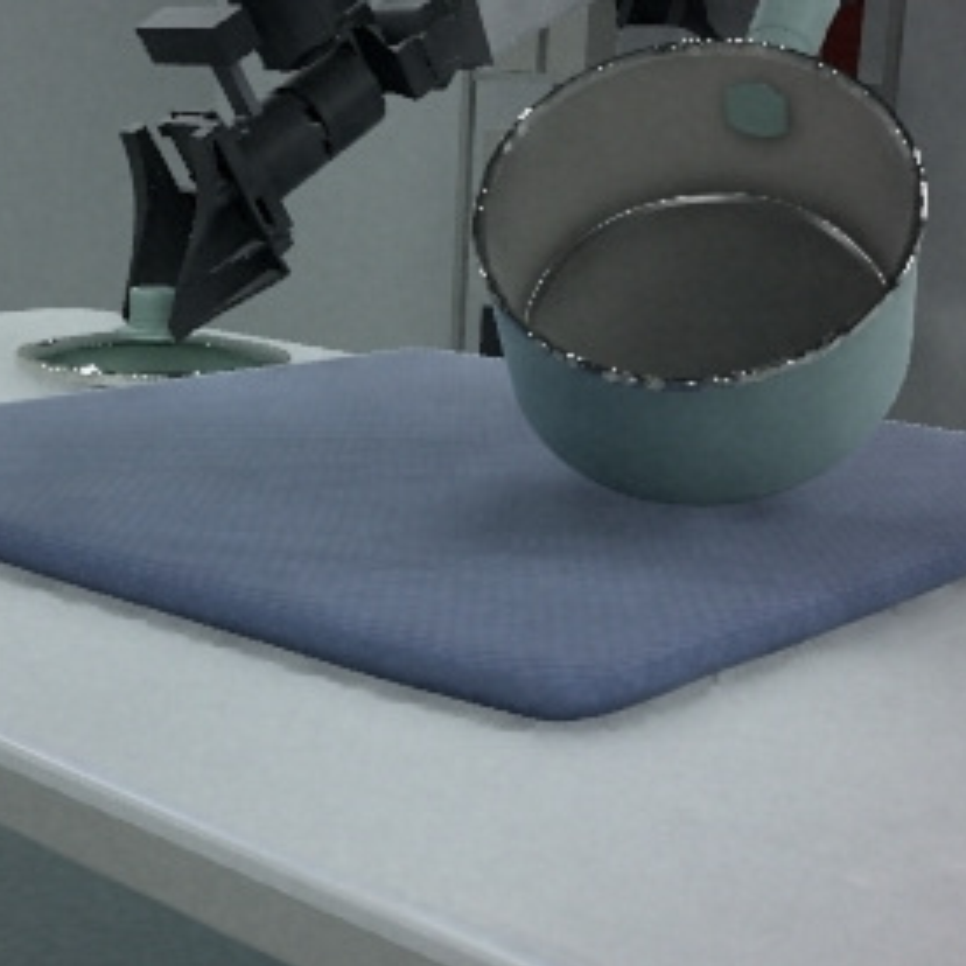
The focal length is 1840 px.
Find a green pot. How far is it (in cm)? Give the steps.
Position in the image: (628, 299)
Edge pixels: (632, 52), (797, 486)
Apparent size = √((797 − 632)² + (486 − 52)²) = 464 px
True size ≈ 18.8 cm
Depth = focal length × true size ÷ apparent size = 1840 × 18.8 ÷ 464 = 74.6 cm
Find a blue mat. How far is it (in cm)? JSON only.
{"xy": [533, 558], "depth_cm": 64.0}
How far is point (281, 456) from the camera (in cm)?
79.4
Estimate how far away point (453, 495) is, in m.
0.732
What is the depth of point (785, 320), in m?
0.765
